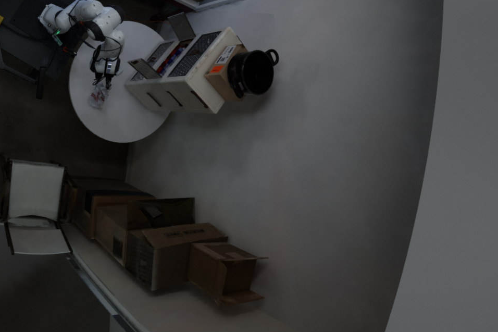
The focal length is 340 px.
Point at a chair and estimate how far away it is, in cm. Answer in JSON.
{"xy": [44, 183], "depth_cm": 209.6}
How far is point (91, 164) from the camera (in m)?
2.877
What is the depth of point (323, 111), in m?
1.817
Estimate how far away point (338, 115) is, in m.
1.754
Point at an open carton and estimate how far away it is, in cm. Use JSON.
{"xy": [148, 260], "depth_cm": 174.3}
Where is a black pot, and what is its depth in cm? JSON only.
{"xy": [250, 65], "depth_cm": 193.7}
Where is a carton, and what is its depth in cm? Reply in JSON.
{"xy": [207, 260], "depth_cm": 179.1}
